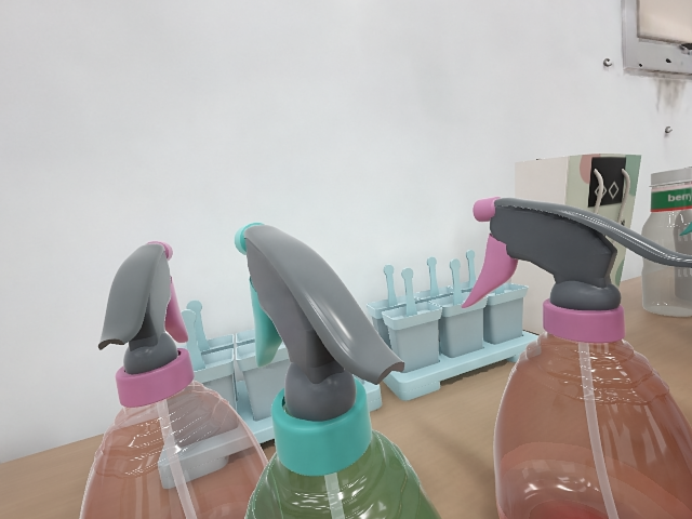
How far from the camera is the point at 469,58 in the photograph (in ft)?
1.499

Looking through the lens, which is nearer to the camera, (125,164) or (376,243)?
(125,164)

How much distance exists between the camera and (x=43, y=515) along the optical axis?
216 mm

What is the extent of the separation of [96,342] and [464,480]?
14.92 inches

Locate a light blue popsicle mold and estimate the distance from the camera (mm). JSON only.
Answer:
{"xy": [430, 374], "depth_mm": 303}

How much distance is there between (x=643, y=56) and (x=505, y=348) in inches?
29.07

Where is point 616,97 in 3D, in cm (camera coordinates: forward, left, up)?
(58.8, -56.1, 33.5)

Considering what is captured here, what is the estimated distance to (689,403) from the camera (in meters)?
0.243

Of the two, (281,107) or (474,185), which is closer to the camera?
(281,107)

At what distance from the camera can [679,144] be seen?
677 millimetres

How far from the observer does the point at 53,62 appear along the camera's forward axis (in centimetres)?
28.5

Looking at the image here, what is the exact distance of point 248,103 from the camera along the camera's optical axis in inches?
13.72

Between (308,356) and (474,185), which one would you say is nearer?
(308,356)

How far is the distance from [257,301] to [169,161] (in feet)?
0.991

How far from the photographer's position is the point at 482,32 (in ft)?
1.517

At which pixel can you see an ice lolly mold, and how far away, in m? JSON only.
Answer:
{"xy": [412, 347], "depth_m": 0.311}

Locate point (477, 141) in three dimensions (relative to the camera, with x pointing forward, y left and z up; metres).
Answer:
(0.471, -0.218, 0.197)

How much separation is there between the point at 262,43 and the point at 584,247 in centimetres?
40.2

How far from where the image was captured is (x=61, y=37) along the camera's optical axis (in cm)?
28.6
